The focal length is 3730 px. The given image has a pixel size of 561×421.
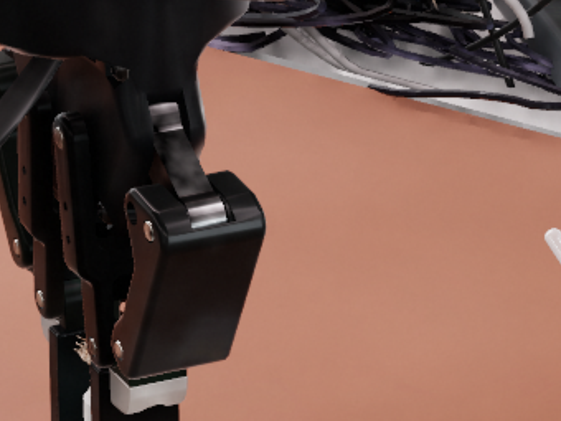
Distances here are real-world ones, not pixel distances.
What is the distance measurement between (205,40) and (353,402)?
0.588 metres

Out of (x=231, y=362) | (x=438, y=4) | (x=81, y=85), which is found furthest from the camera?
(x=438, y=4)

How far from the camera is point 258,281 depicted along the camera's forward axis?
5.226 ft

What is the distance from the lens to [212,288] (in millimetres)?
901

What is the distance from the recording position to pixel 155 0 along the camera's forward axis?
891mm

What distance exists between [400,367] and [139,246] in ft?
2.034

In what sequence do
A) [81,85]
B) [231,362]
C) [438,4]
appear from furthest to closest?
[438,4] → [231,362] → [81,85]

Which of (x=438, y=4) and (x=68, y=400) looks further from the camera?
(x=438, y=4)

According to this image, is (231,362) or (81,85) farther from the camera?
(231,362)

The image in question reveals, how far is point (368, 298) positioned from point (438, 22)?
279 mm

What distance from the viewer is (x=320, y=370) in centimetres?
150.6

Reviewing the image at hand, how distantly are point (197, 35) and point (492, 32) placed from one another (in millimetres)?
926

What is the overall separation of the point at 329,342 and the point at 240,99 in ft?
0.966

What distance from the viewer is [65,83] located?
93.1cm

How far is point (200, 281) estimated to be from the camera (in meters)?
0.897

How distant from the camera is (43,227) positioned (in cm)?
95.5

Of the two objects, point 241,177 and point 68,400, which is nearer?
point 68,400

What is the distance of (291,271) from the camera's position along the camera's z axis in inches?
63.09

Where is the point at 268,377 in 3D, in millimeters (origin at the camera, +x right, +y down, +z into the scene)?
(-5, 67, 1501)

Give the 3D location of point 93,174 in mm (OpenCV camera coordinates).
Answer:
(-46, -9, 924)

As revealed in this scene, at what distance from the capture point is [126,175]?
0.908 meters

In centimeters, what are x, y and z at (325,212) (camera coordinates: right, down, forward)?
(2.0, 0.1, 166.5)

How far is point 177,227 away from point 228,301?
34 mm
